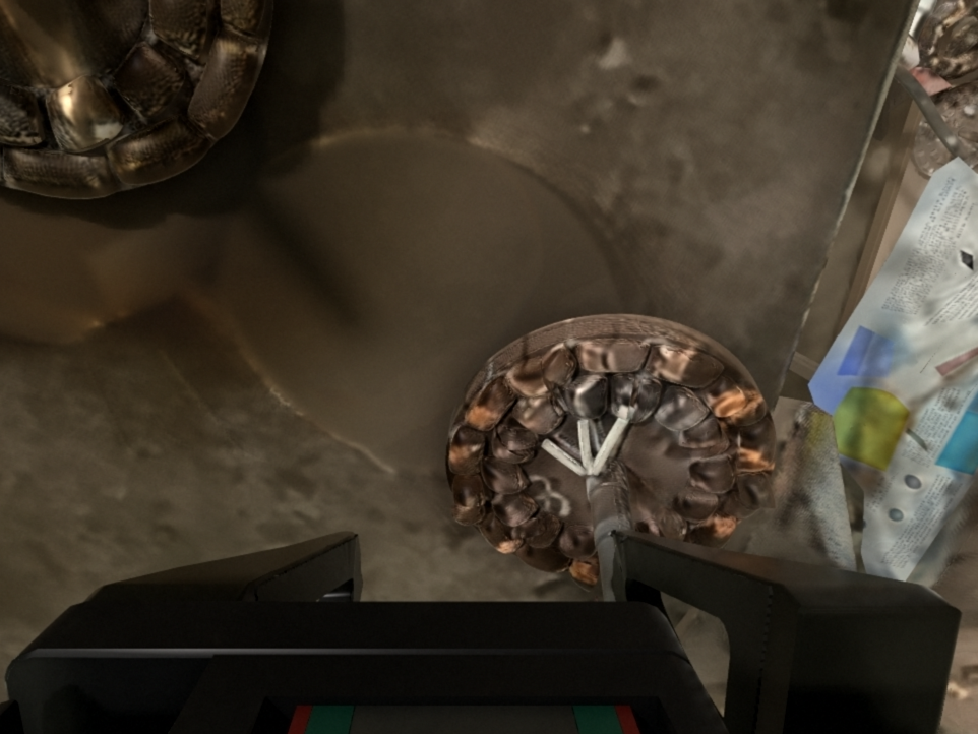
wrist-cam gripper alignment to the spot at pixel (661, 355) - 7.0 cm to the right, then 2.8 cm up
the stator at (571, 411) left or right of hand - Right
L/R of the spot at pixel (563, 324) w.r.t. gripper - Right
TCP vertical move in camera frame for the spot at pixel (563, 324) - Up
the spot at pixel (12, 90) left/right from fingers - 14.2 cm to the left
